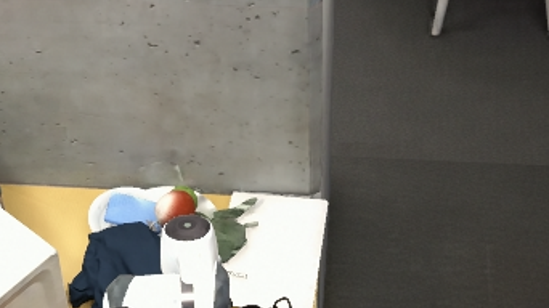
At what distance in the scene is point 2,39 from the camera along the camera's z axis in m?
2.29

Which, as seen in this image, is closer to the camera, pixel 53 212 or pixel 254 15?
pixel 254 15

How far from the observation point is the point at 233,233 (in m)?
2.42

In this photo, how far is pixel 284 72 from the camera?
2.29 metres

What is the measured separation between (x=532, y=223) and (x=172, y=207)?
4.703 feet

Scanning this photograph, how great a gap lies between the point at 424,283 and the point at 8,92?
139.2 centimetres

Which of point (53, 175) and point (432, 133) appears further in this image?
point (432, 133)

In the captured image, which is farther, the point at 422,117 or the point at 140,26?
the point at 422,117

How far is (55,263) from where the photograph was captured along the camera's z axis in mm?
2089

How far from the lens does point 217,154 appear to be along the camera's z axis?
246.0 centimetres

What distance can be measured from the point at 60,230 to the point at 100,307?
0.27 meters

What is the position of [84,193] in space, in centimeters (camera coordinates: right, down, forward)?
(-40.2, 8.3, 254.6)

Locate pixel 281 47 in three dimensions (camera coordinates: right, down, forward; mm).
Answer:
(13, -198, 2251)

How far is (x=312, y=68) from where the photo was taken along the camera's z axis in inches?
90.02

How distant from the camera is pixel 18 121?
2438mm

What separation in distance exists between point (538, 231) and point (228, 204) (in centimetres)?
124.3

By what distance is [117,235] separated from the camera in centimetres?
236.0
